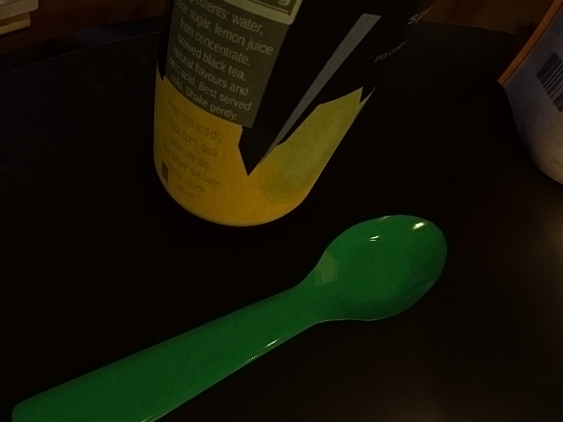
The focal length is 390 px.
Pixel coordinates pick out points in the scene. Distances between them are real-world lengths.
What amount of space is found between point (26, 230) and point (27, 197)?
12 millimetres

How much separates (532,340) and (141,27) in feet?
2.255

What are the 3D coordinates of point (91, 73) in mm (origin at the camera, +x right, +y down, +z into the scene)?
(-82, -59, 147)

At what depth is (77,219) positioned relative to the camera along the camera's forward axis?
0.379 feet

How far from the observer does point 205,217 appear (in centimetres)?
11.6

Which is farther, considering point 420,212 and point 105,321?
point 420,212

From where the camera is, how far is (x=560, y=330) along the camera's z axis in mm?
145

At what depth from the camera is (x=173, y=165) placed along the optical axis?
104 millimetres

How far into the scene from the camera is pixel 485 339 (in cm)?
13.2

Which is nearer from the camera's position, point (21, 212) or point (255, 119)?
point (255, 119)

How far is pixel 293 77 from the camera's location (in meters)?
0.069

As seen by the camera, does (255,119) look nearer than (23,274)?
Yes

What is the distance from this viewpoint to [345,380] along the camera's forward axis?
0.365 feet

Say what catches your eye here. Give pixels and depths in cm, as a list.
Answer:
- green spoon [404,264]: 13.6 cm

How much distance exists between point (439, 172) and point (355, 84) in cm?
11.2

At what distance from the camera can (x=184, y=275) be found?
0.380ft

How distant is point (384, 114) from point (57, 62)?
6.04 inches

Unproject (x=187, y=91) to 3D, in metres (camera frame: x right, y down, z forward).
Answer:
(-0.021, -0.026, 0.080)
